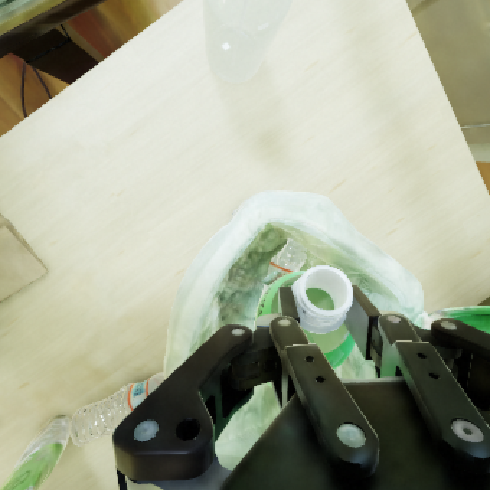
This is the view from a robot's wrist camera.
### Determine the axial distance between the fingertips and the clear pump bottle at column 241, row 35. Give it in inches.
4.6 in

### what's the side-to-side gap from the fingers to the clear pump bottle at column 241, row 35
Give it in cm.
4.3 cm to the left

